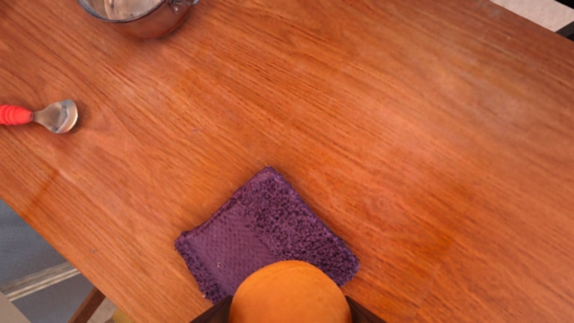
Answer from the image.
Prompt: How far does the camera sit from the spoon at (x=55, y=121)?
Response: 7.7 inches from the camera.

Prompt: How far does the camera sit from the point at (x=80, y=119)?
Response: 7.7 inches from the camera.

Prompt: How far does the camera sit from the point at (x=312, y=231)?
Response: 5.9 inches from the camera.

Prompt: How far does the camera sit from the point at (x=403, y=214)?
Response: 6.4 inches from the camera.

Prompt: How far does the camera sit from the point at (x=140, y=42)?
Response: 7.8 inches from the camera.

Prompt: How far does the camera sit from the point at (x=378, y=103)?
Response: 6.7 inches from the camera.

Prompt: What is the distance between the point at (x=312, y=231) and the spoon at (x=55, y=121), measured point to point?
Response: About 10.2 inches, straight-line.

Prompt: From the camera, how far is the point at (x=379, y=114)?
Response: Around 6.7 inches.

